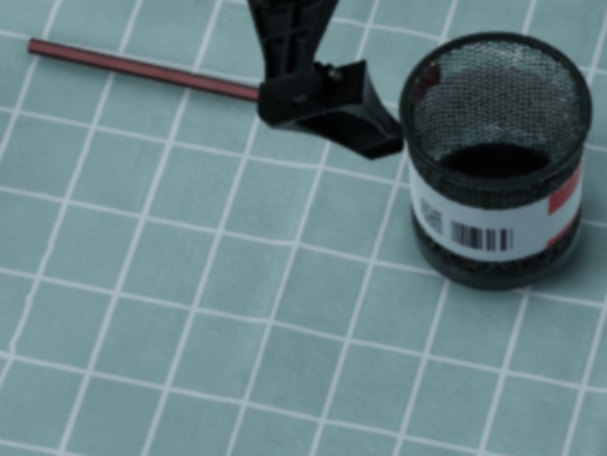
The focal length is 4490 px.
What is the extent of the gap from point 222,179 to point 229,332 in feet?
0.304

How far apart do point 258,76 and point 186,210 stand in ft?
0.294

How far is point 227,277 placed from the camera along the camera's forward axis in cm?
221.8

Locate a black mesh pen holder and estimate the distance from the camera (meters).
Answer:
(456, 212), 2.157 meters

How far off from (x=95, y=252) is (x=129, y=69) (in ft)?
0.358

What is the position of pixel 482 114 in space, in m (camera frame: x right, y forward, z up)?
(0.089, 2.225, 0.056)

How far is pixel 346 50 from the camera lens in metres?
2.296

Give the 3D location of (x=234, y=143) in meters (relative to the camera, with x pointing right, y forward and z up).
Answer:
(-0.035, 2.265, 0.042)

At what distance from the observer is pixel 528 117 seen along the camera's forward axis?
2221 millimetres

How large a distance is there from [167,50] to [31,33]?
0.071 meters

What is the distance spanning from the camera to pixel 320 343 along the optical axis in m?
2.193

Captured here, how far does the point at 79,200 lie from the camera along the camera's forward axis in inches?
88.53

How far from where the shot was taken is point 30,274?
2.223 meters

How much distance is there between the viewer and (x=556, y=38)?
7.535ft

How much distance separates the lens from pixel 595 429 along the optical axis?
2.158m
